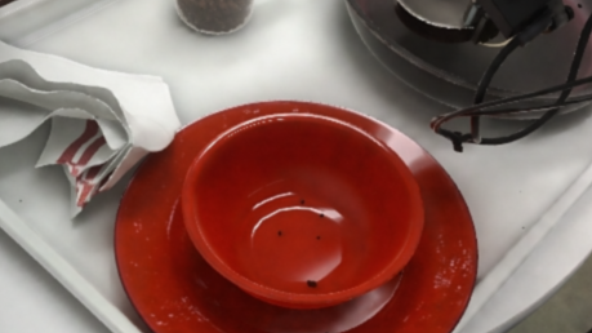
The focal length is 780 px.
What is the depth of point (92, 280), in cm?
53.4
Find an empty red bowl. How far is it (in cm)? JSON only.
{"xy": [323, 192], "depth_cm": 59.7}
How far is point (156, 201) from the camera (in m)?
0.56
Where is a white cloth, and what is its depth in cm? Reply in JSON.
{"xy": [89, 140], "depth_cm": 57.6}
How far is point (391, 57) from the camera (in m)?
0.66
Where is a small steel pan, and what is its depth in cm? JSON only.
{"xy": [443, 10], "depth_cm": 70.0}
